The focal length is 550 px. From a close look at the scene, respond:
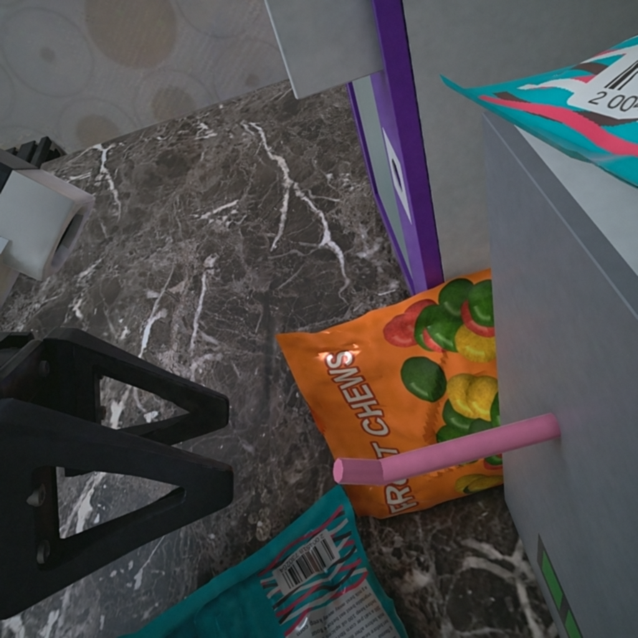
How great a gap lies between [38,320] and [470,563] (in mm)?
405

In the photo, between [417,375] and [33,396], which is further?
[417,375]

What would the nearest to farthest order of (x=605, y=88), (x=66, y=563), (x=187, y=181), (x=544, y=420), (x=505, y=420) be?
(x=605, y=88) → (x=544, y=420) → (x=66, y=563) → (x=505, y=420) → (x=187, y=181)

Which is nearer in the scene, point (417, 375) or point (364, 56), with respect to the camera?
point (364, 56)

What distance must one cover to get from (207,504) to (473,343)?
0.132 meters

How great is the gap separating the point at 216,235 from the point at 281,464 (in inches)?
9.57

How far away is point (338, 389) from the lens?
0.870 feet

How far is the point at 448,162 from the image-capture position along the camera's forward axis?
0.211 meters

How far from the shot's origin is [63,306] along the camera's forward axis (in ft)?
1.601

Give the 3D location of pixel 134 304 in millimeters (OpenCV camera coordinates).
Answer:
(-154, -12, 462)

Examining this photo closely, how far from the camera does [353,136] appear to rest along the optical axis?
0.538m

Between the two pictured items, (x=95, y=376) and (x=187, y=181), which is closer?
(x=95, y=376)

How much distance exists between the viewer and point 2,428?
16.1 centimetres

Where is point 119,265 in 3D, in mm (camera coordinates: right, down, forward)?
(-183, -49, 505)

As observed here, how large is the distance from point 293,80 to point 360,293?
0.225 metres

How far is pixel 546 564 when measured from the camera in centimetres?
21.5

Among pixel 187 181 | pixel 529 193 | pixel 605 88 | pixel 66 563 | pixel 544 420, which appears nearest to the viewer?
pixel 605 88

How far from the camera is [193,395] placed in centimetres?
25.2

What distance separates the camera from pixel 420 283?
281 mm

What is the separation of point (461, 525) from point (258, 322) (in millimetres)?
203

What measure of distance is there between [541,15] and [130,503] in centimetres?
32.3

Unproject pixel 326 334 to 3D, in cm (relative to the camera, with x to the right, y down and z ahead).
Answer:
(0.4, 0.7, 25.5)

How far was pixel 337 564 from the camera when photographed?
0.248 meters
